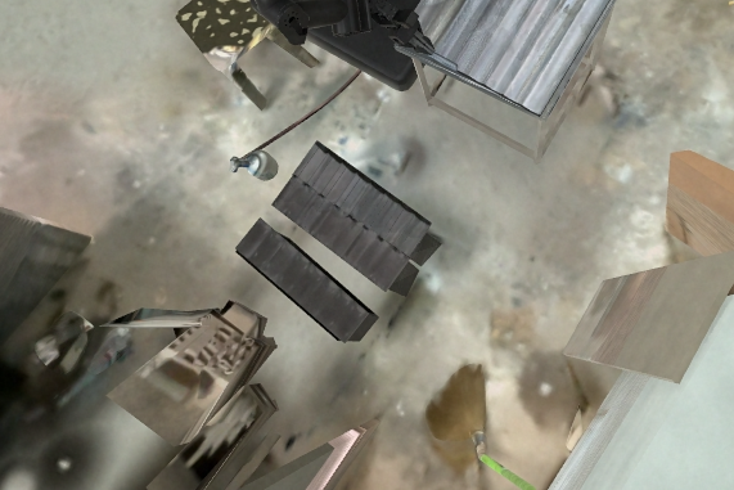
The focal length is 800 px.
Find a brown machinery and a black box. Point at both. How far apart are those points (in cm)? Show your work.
Brown machinery: at (224, 344), depth ≈ 265.3 cm
Black box: at (331, 306), depth ≈ 255.9 cm
Difference in the image plane ≈ 39.1 cm
Depth difference = 265.3 - 255.9 = 9.4 cm
Straight-line distance = sqrt(difference in the image plane^2 + depth difference^2) = sqrt(39.1^2 + 9.4^2) = 40.2 cm
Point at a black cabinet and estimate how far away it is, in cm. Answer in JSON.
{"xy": [358, 245], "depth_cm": 258.9}
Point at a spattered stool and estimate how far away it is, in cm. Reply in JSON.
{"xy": [228, 27], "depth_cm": 278.8}
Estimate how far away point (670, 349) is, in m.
1.67
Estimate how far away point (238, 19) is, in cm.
278.9
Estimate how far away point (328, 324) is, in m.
2.55
